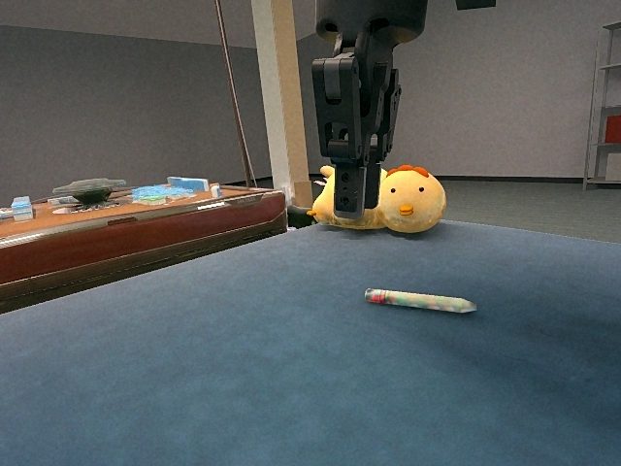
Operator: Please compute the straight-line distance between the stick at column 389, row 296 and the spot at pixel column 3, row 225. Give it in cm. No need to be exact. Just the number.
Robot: 118
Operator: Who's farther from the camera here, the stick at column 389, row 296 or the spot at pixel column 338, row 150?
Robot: stick at column 389, row 296
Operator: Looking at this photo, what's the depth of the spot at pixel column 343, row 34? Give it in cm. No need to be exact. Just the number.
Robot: 22
